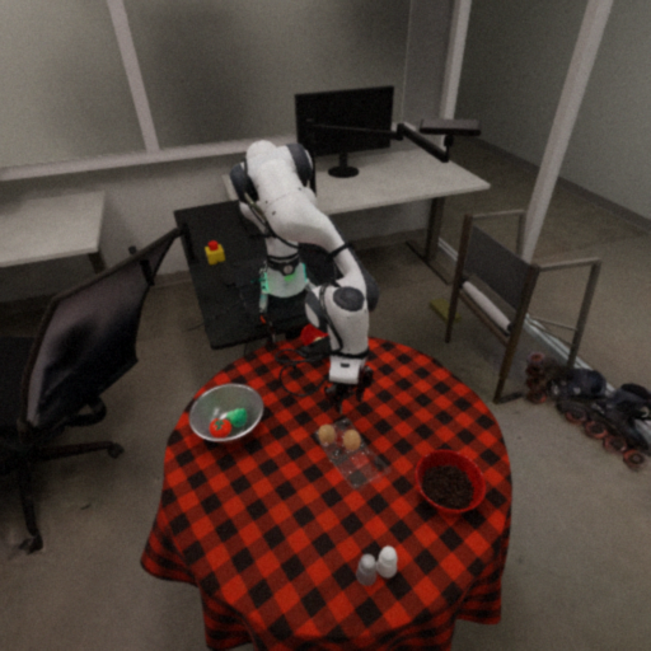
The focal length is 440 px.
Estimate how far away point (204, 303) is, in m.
1.676
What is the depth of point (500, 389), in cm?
216.3
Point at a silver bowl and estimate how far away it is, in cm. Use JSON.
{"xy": [237, 393], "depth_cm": 126.4}
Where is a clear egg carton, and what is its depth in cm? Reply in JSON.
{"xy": [360, 471], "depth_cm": 111.4}
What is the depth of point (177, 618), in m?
1.517
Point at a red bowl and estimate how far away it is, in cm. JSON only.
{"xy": [448, 458], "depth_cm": 110.3}
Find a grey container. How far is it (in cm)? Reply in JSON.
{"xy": [368, 560], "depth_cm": 88.0}
